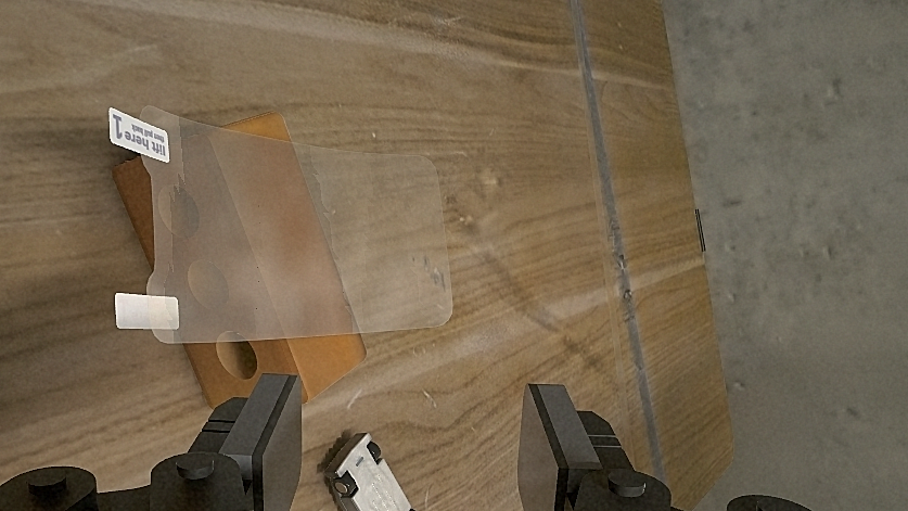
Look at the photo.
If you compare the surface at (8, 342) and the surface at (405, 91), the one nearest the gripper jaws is the surface at (8, 342).
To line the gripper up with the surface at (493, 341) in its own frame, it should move 0.05 metres to the right and 0.10 metres down.
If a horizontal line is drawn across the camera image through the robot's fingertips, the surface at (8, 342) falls above it.
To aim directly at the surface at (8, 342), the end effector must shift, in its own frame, down.
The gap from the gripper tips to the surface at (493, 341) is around 0.36 metres.
